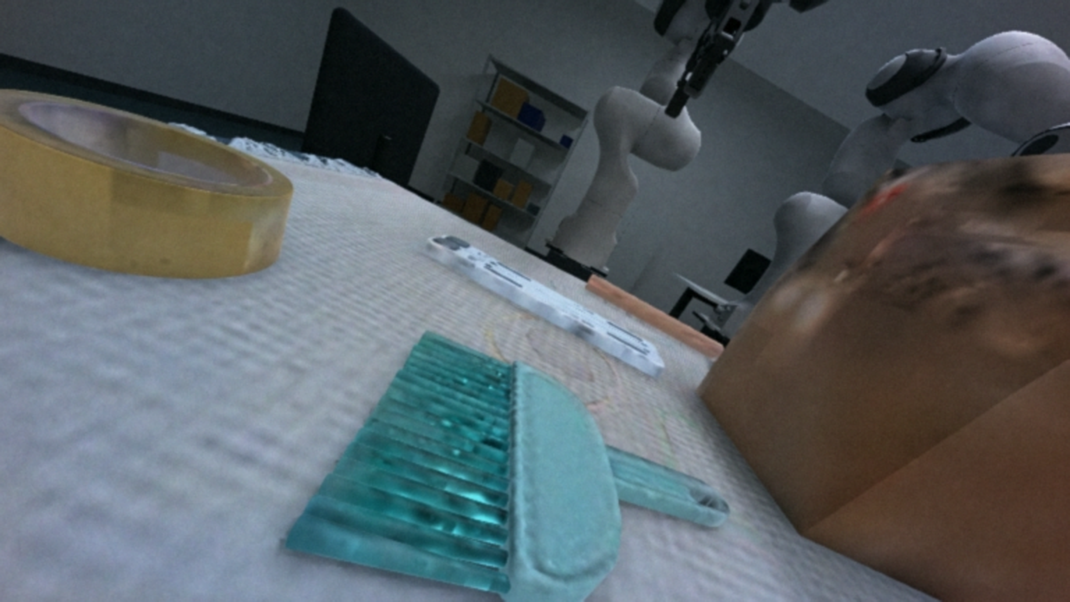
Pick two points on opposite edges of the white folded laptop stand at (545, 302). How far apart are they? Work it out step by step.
Actual size: about 27.5 cm
Endpoints: (428, 238), (664, 367)
Size in pixels = sqrt((664 - 428)^2 + (367 - 238)^2) = 269 px
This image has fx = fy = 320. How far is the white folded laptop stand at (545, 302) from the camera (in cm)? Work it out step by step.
Distance = focal length * actual size / size in pixels = 320 * 27.5 / 269 = 32.7 cm
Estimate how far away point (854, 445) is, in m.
0.19
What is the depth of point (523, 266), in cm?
48.0
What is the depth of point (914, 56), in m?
0.64
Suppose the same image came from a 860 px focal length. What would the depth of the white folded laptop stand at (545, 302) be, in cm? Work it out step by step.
Distance = focal length * actual size / size in pixels = 860 * 27.5 / 269 = 87.9 cm
